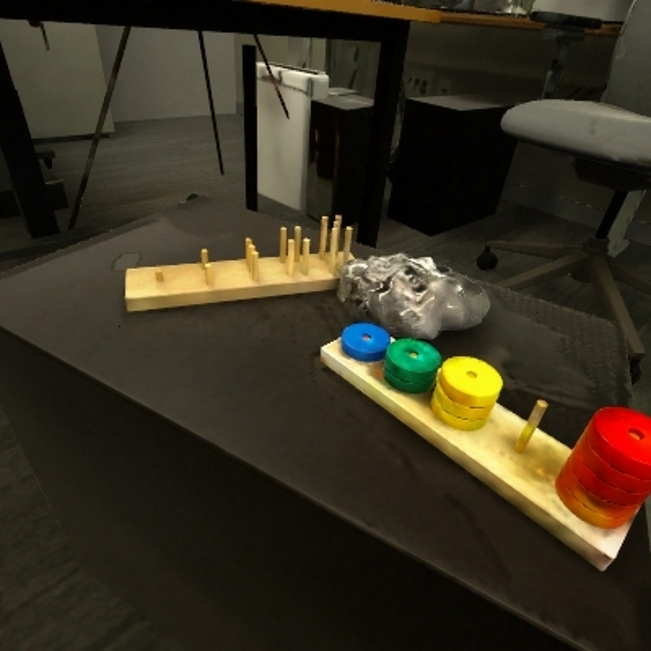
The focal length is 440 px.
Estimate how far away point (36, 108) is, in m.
2.23
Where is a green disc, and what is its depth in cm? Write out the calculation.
Position in the image: (406, 365)
Edges: (385, 360), (440, 360)
Apparent size = 440 - 385 = 55 px
Physical size ~ 3.6 cm
Depth = focal length * physical size / apparent size = 440 * 3.6 / 55 = 28.8 cm
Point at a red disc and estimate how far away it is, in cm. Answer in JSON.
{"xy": [611, 422], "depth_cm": 20.9}
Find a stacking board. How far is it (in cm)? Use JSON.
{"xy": [519, 450], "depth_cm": 25.2}
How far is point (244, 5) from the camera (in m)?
0.66
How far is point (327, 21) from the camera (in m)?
0.77
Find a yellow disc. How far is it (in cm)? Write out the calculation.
Position in the image: (458, 384)
Edges: (439, 371), (499, 391)
Apparent size = sqrt((499 - 439)**2 + (391 - 371)**2) = 63 px
Physical size ~ 3.5 cm
Depth = focal length * physical size / apparent size = 440 * 3.5 / 63 = 24.4 cm
